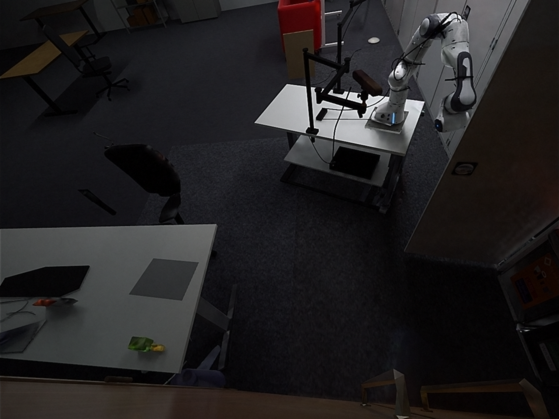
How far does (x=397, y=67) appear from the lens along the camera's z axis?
5.102 ft

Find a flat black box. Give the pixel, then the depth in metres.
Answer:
[359, 166], 2.165 metres

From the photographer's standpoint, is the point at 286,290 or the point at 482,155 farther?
the point at 286,290

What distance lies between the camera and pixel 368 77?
0.985 m

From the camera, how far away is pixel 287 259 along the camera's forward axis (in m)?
2.217

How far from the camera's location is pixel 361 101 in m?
2.100

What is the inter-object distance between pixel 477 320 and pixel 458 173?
1.120 metres

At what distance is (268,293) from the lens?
6.806 feet

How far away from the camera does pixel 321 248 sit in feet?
7.299

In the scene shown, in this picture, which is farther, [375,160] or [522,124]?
[375,160]

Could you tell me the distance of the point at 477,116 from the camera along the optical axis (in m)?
1.040

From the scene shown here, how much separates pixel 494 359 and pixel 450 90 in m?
2.288

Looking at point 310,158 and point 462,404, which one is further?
point 310,158

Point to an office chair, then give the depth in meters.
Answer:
[174,170], 1.853 meters

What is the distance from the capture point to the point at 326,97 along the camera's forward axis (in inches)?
44.95

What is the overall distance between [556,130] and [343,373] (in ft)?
5.517

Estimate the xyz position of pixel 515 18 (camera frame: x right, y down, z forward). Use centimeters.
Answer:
(149.4, -121.4, 163.4)

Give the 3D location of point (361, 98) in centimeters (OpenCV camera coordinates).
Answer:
(33.0, -44.6, 103.4)

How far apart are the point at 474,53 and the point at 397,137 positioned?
3.618 ft
